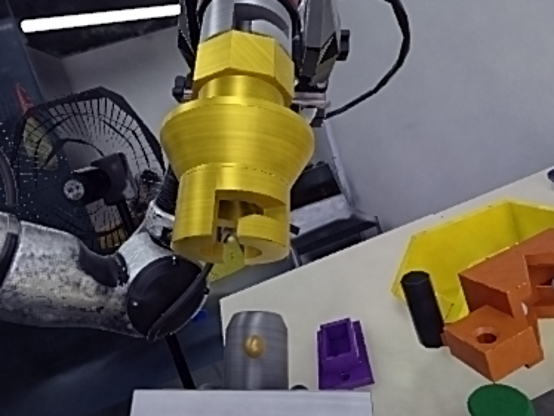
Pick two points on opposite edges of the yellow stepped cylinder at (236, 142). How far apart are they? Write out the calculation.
True span: about 4.1 cm
Edges: (159, 142), (313, 142)
Span in pixels = 313 - 159 = 154 px
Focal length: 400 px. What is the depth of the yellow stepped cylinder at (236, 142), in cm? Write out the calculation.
Depth = focal length * true span / span in pixels = 400 * 4.1 / 154 = 10.6 cm
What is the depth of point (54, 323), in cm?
27.7
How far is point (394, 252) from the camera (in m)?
0.645
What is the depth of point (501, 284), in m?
0.173
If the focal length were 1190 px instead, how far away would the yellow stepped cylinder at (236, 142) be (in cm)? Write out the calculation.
Depth = focal length * true span / span in pixels = 1190 * 4.1 / 154 = 31.7 cm
